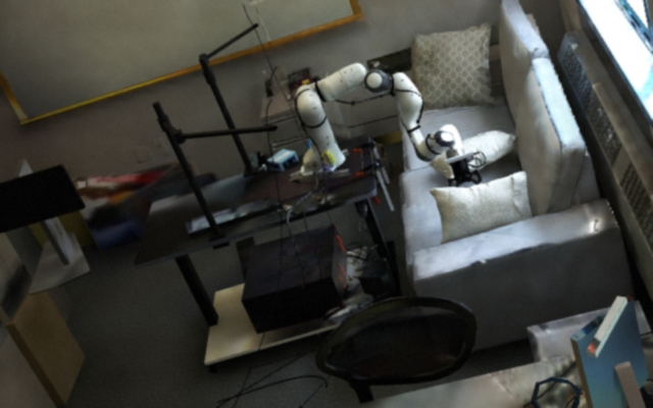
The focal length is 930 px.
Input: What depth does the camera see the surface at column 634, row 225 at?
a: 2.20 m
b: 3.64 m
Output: b
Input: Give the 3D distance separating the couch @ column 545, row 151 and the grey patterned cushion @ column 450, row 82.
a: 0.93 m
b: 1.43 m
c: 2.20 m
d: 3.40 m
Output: b
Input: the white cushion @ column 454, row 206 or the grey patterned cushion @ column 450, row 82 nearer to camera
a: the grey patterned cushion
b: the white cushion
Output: b
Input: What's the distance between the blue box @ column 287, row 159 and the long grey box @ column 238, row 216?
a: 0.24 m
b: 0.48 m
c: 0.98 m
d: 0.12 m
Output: b
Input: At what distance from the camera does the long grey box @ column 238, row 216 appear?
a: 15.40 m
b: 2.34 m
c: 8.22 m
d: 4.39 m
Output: d
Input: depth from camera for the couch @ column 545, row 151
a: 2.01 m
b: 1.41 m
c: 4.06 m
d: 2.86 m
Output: c
